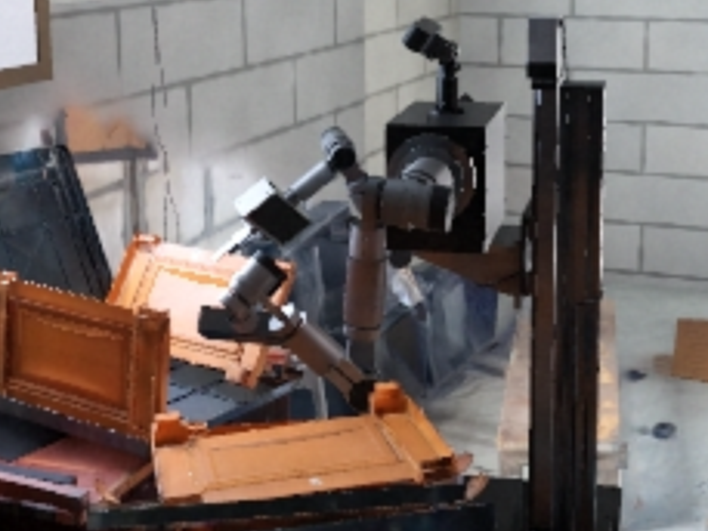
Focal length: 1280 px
**Question:** Check which of the spot at pixel 196,291 and the spot at pixel 440,205 is farther from the camera.
[A] the spot at pixel 440,205
[B] the spot at pixel 196,291
**Answer:** B

**Question:** what is distance of the orange side panel near 106,381 to the camera
[A] 2.2 m
[B] 4.5 m
[C] 1.0 m
**Answer:** A

**Question:** Could you work out the distance between the orange side panel near 106,381 and the spot at pixel 440,205?
[A] 0.6 m
[B] 2.0 m
[C] 0.9 m
[D] 1.3 m
**Answer:** A

**Question:** Please verify whether the lens is less than 5 m from the spot at pixel 545,245.
[A] Yes
[B] No
**Answer:** A

**Question:** Estimate, in the real 3D scene, the distance from the spot at pixel 545,245 to the spot at pixel 258,430.
[A] 1.0 m
[B] 0.7 m
**Answer:** B

**Question:** how far away is the spot at pixel 347,353 from the camera in this shot
[A] 3.7 m
[B] 1.2 m
[C] 2.1 m
[D] 0.7 m
**Answer:** C

